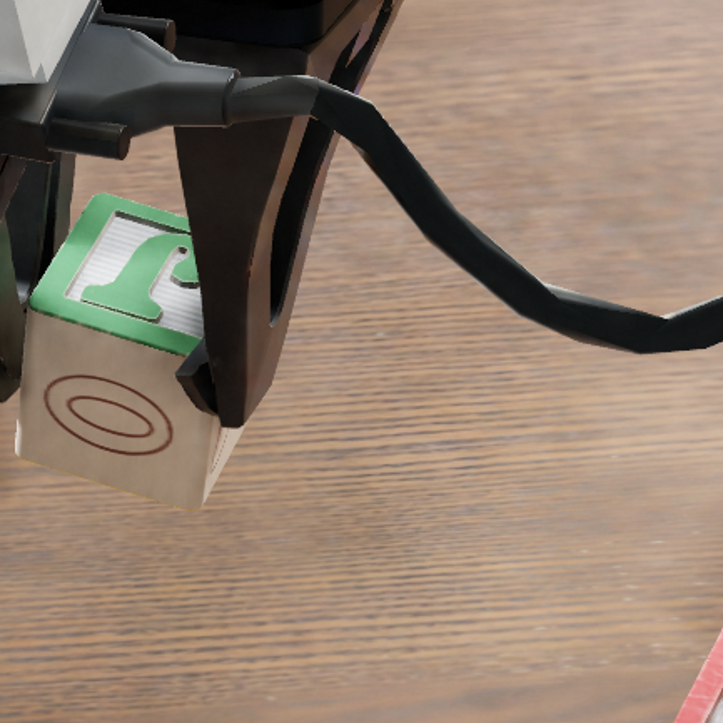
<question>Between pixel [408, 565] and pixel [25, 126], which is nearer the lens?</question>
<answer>It's pixel [25, 126].</answer>
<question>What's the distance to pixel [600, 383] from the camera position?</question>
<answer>Roughly 0.813 m.</answer>
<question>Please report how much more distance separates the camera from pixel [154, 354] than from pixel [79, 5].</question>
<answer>It's 0.100 m farther away.</answer>
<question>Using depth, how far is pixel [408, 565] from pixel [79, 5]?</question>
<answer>Estimated: 0.216 m.</answer>
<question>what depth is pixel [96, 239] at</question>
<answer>Maybe 0.694 m.</answer>
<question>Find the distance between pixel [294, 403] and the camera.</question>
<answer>Around 0.809 m.</answer>
